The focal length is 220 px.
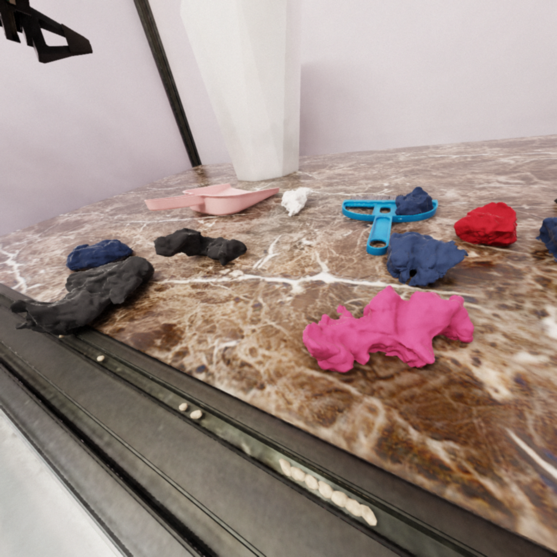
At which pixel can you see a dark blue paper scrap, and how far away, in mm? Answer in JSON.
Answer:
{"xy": [414, 246], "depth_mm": 174}

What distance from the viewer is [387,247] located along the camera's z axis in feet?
0.647

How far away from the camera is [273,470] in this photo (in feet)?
0.321

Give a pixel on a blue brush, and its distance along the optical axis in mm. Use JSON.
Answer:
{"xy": [378, 218], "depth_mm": 249}

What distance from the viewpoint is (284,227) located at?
28.2cm

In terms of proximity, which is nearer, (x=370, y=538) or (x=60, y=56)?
(x=370, y=538)

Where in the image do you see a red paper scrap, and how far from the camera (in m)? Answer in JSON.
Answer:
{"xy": [496, 227], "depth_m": 0.176}

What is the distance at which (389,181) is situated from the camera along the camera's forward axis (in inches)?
14.53

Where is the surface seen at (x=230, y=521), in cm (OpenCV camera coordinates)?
(-1.8, 9.0, 8.1)

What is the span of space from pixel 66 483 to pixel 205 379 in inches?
2.68

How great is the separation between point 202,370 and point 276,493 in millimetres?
72

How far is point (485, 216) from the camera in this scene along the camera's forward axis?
0.596ft

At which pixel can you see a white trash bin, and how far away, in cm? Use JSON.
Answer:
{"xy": [221, 38], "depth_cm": 35.9}

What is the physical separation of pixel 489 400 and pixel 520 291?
0.304 ft

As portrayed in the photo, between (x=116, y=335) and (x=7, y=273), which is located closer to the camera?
(x=116, y=335)

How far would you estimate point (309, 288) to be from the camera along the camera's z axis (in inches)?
7.05

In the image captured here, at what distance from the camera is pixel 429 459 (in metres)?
0.086

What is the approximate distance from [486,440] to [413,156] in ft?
1.815

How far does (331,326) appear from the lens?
0.129 metres

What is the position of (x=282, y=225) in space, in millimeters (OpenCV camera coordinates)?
(5, -70, 288)

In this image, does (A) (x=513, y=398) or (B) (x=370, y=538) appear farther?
(A) (x=513, y=398)
